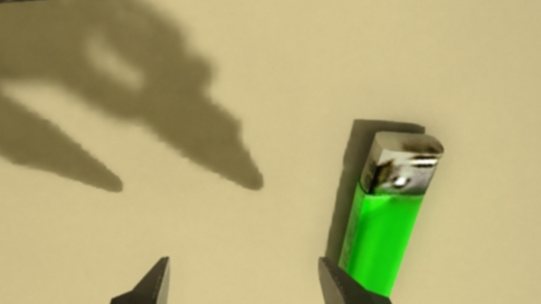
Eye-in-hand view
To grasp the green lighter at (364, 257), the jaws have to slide right.
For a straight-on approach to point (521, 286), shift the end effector 12.7 centimetres right and 4.1 centimetres down.
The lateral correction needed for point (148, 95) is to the left.
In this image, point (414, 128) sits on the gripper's right.
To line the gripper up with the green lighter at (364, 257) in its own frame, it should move 4.8 centimetres right and 1.1 centimetres down.
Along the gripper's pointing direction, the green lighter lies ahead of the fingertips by 2.4 centimetres.
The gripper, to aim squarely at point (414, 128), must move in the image up.
